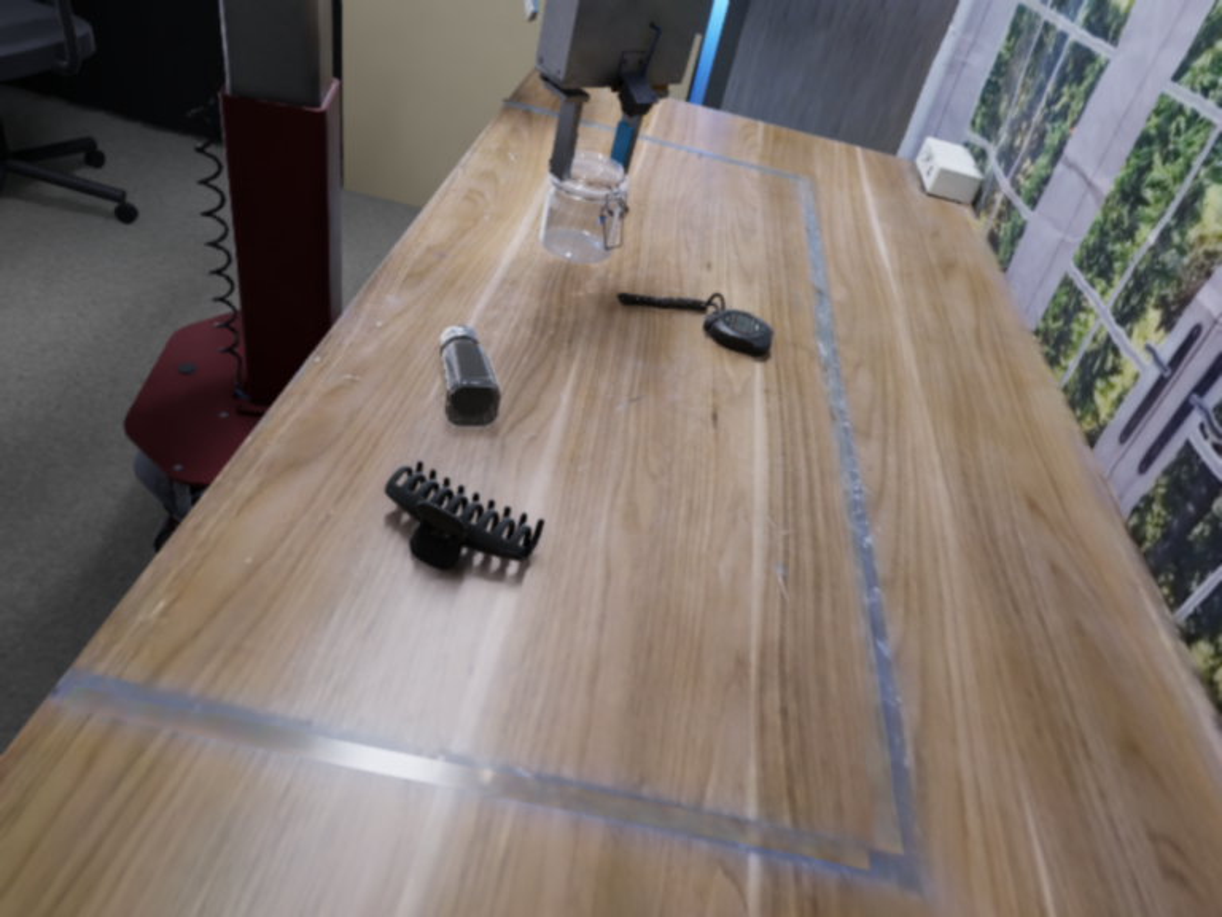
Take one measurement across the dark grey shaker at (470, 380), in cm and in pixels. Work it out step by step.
Actual span ≈ 4.7 cm
Opposite edges: (440, 384), (496, 378)
Apparent span = √((496 − 440)² + (384 − 378)²) = 56 px
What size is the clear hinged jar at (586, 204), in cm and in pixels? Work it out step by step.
Actual span ≈ 11.1 cm
Opposite edges: (576, 262), (595, 152)
Apparent span = √((595 − 576)² + (262 − 152)²) = 112 px
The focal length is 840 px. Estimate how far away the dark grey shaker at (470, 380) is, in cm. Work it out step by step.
Depth = focal length × actual span / apparent span = 840 × 4.7 / 56 = 70.5 cm
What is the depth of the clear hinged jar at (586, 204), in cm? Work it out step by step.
Depth = focal length × actual span / apparent span = 840 × 11.1 / 112 = 83.2 cm
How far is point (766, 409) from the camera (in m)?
0.790
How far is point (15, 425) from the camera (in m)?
1.753
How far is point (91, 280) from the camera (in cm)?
217.3
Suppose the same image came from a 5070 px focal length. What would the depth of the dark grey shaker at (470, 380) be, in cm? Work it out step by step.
Depth = focal length × actual span / apparent span = 5070 × 4.7 / 56 = 425.5 cm
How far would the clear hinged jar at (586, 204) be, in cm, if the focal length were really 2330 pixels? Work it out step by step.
Depth = focal length × actual span / apparent span = 2330 × 11.1 / 112 = 230.9 cm
